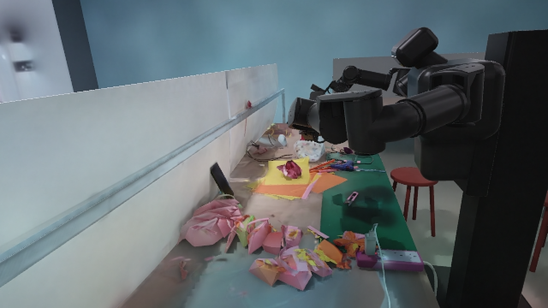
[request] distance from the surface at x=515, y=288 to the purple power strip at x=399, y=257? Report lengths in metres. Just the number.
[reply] 0.57
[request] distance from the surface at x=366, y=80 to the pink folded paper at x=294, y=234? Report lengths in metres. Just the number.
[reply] 0.93
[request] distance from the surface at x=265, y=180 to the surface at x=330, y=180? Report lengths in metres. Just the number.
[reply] 0.30
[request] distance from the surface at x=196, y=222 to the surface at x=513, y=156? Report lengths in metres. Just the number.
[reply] 0.99
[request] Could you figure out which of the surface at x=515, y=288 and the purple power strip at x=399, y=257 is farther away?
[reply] surface at x=515, y=288
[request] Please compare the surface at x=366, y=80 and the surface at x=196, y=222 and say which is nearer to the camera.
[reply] surface at x=196, y=222
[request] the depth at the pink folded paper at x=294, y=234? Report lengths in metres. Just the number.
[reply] 0.93
